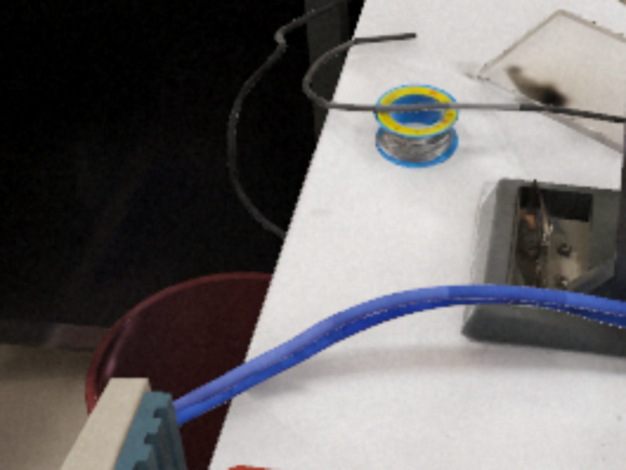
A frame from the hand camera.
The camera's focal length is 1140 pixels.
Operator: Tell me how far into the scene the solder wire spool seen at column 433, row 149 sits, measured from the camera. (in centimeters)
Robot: 53.6 cm
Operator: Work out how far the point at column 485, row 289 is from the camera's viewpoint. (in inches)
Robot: 15.9 in
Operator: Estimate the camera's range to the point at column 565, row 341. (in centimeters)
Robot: 45.0 cm
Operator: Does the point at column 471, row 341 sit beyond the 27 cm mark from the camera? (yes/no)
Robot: Yes
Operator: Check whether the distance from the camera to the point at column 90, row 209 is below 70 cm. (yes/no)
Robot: No
